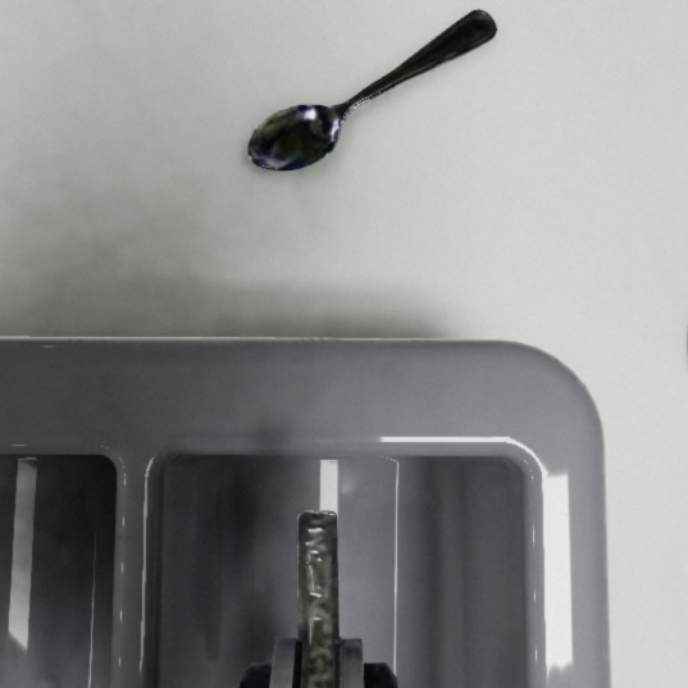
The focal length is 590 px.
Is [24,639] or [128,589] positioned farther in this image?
[24,639]

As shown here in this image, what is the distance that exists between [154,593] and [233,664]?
87mm

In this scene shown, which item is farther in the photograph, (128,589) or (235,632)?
(235,632)

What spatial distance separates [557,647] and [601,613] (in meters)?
0.02

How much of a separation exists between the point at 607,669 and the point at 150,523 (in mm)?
142

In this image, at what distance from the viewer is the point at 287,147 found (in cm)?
28.5

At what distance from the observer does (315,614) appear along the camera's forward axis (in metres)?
0.13

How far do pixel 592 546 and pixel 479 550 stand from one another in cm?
4.9

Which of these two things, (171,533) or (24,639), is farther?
(24,639)

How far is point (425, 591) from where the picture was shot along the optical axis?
0.830 ft

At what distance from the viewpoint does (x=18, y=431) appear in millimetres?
177

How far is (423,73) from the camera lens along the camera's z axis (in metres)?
0.29

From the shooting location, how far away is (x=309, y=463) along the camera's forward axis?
271 mm

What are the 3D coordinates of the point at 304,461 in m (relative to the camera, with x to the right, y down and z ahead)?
(-0.018, 0.054, 0.270)

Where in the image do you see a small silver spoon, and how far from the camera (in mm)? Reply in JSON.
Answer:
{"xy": [303, 145], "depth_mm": 287}

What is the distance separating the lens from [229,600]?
0.24 metres

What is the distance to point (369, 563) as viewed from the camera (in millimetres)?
267

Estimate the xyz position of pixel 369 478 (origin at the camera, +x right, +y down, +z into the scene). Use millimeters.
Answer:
(12, 62, 271)
